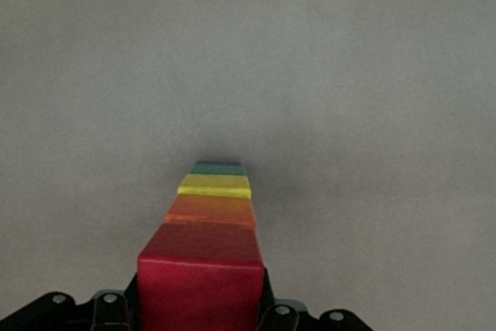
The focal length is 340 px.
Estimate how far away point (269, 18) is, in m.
0.355
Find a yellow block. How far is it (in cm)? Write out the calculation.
Pixel: (217, 183)
Opposite edges: (182, 182), (249, 188)
Size in the image = √((249 - 182)² + (188 - 182)²) = 67 px
Real size ≈ 5.0 cm
Depth = focal length × real size / size in the image = 340 × 5.0 / 67 = 25.4 cm
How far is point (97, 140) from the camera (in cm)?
37.9
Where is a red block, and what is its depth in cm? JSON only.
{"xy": [207, 324], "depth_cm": 12.5}
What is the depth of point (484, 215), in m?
0.396
